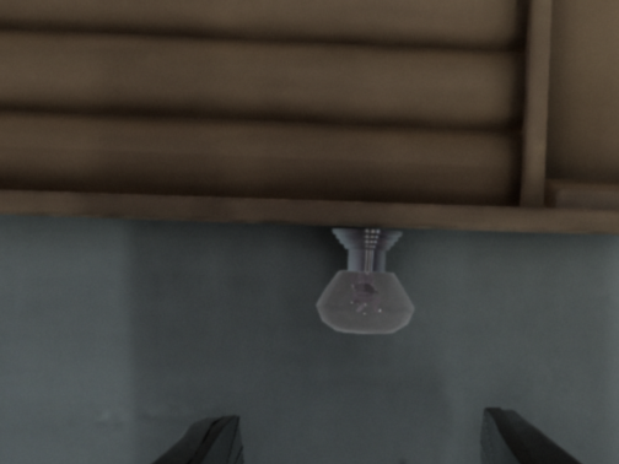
From where the picture was taken, pixel 598,43 is about 16.9 cm away.
Seen from the wrist camera, pixel 598,43 is offset from the fingertips by 5.0 cm to the right.
